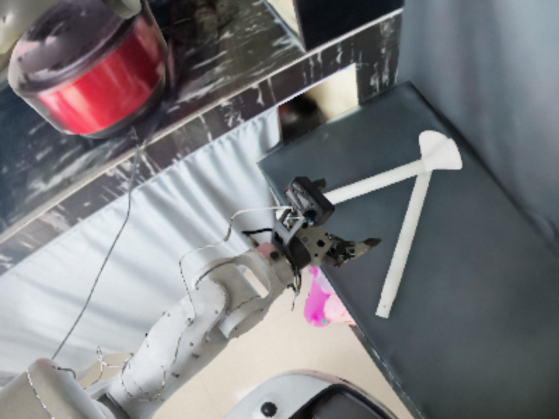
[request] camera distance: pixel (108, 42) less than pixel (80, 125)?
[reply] Yes.
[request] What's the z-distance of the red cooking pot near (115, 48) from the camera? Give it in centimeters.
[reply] Its depth is about 61.8 cm.
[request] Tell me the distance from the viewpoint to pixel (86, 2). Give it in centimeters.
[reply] I'd say 70.5 cm.
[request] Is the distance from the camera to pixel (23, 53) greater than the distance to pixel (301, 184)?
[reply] Yes.
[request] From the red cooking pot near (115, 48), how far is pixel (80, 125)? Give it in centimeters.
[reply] Around 17.6 cm.
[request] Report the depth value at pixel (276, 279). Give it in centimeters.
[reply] About 57.9 cm.
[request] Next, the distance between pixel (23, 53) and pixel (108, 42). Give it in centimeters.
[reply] Close to 23.3 cm.
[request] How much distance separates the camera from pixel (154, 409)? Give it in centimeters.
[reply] 58.6 cm or so.
